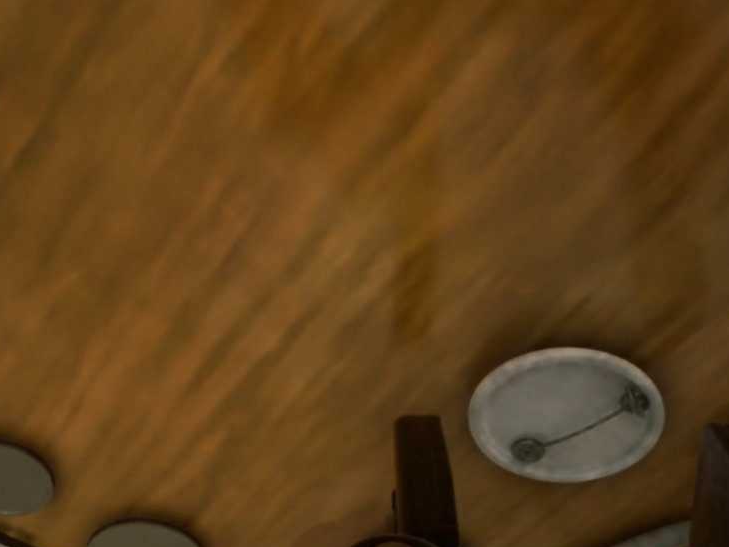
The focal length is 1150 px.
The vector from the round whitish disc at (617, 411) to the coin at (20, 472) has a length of 10cm.
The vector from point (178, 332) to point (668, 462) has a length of 8cm.
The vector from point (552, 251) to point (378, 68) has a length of 4cm.
